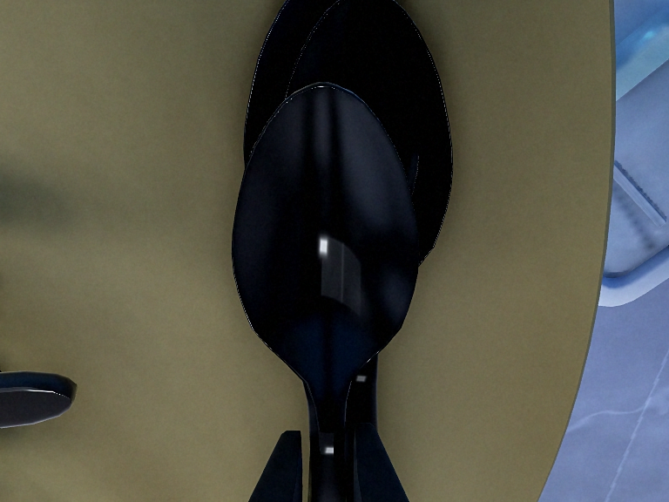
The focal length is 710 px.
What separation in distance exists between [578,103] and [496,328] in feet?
0.154

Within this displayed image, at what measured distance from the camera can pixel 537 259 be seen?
13.1 cm

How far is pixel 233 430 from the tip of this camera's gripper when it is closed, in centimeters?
3.3

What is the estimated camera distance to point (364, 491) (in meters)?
0.103

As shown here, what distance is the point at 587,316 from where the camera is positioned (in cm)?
13.8

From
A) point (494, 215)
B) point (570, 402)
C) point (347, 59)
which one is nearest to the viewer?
point (347, 59)

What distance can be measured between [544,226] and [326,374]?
47 millimetres

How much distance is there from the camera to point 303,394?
149mm

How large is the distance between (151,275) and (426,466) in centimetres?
7.6

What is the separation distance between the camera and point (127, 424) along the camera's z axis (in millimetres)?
154

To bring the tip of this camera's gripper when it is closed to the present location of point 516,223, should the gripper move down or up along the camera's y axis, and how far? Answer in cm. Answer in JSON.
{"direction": "up", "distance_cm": 4.1}

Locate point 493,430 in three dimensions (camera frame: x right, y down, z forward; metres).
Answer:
(0.035, 0.039, 0.155)

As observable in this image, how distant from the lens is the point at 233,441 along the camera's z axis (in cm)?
15.7

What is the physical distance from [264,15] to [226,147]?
0.90 inches

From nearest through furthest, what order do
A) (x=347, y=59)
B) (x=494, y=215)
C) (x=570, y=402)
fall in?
(x=347, y=59) → (x=494, y=215) → (x=570, y=402)

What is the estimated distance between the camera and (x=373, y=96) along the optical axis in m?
0.106

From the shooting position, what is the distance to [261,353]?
143 millimetres

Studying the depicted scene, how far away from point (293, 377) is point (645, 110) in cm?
57.2

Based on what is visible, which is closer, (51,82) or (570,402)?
(51,82)

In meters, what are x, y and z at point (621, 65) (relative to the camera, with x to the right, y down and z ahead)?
(0.238, -0.153, 0.592)

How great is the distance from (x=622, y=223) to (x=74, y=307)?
0.641 m

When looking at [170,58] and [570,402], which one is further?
[570,402]

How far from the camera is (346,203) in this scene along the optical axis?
0.345ft

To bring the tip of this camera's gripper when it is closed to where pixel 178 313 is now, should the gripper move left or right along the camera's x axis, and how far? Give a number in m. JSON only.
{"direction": "left", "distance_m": 0.029}

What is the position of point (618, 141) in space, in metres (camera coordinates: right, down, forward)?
(0.255, -0.098, 0.640)

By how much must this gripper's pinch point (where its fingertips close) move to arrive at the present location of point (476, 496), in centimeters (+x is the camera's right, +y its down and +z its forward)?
(3.4, 2.1, 3.7)

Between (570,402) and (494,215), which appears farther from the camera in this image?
(570,402)
